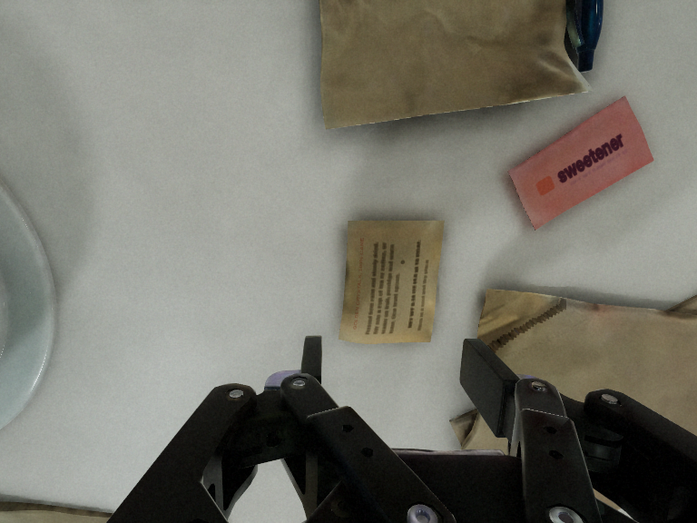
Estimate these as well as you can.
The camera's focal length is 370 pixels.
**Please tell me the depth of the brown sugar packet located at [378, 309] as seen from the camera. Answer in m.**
0.185 meters

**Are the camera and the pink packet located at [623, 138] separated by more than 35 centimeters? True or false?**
false

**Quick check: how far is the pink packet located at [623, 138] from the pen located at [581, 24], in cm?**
5.5 centimeters

